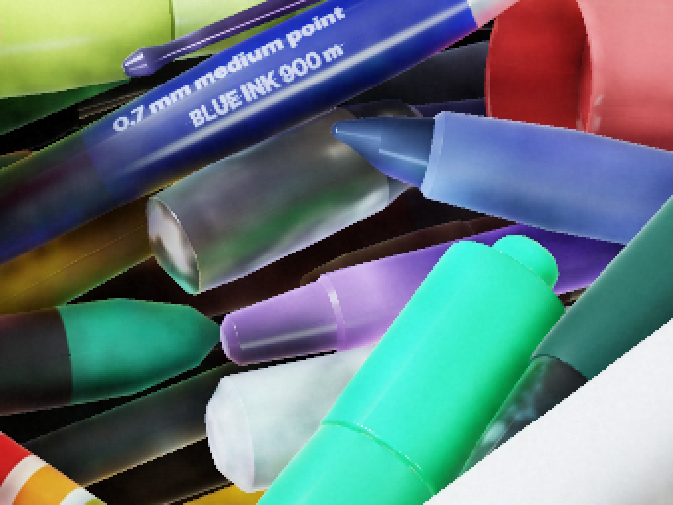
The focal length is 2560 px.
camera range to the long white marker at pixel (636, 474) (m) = 0.231
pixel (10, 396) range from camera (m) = 0.276
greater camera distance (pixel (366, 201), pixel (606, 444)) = pixel (366, 201)
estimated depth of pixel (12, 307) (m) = 0.280
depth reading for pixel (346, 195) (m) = 0.272
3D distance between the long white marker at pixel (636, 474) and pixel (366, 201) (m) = 0.055
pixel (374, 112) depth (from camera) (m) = 0.275
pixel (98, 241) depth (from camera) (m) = 0.280
